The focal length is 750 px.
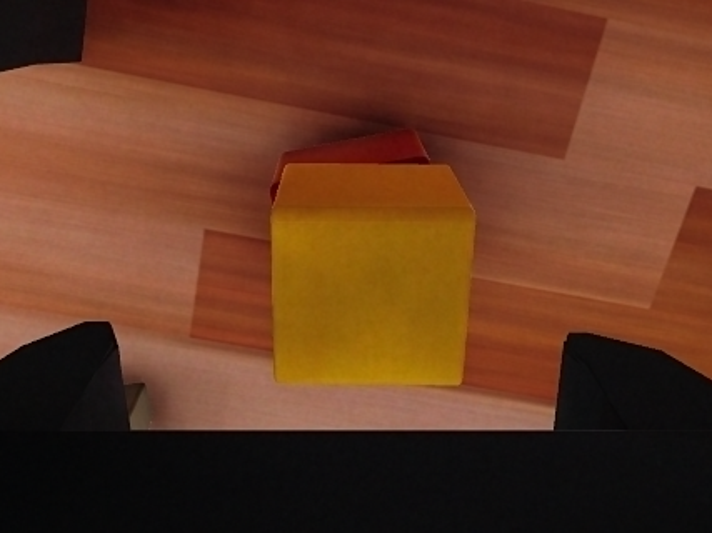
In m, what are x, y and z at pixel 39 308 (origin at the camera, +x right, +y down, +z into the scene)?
(-0.075, 0.010, 0.176)

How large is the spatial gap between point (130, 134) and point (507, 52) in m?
0.082

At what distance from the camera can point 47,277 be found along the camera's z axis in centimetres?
17.3

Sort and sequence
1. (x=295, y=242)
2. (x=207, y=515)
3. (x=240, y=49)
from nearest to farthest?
1. (x=207, y=515)
2. (x=295, y=242)
3. (x=240, y=49)

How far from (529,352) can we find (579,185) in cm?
4.2

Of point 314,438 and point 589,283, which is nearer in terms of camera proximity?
point 314,438

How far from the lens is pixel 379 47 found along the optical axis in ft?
0.512

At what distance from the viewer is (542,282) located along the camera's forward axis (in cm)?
17.6

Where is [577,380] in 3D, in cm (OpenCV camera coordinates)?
(2.5, 1.3, 8.5)

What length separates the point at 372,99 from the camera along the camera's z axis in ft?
0.525

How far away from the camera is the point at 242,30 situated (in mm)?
154

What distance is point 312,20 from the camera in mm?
154

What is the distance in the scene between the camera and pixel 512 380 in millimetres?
186

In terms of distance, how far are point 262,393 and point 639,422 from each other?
0.413 feet

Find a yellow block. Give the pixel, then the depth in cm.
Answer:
[382, 272], 11.0 cm

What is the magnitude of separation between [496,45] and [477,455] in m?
0.145

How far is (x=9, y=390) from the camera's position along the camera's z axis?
0.240 feet
